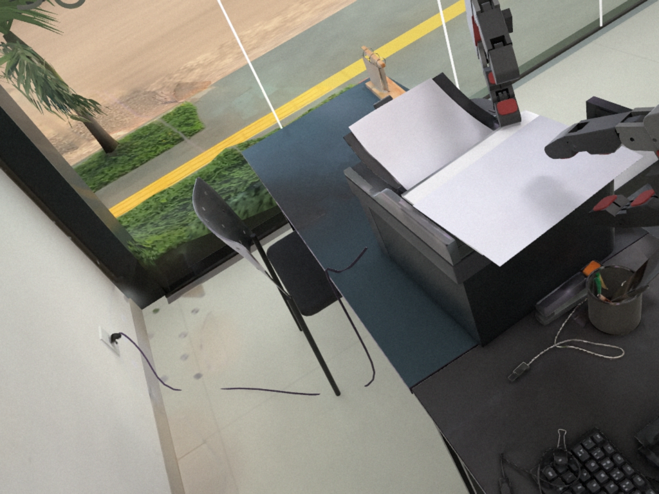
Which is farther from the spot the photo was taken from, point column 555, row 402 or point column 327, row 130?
point column 327, row 130
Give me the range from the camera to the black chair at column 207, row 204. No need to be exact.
169 cm
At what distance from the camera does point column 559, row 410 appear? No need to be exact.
93 cm
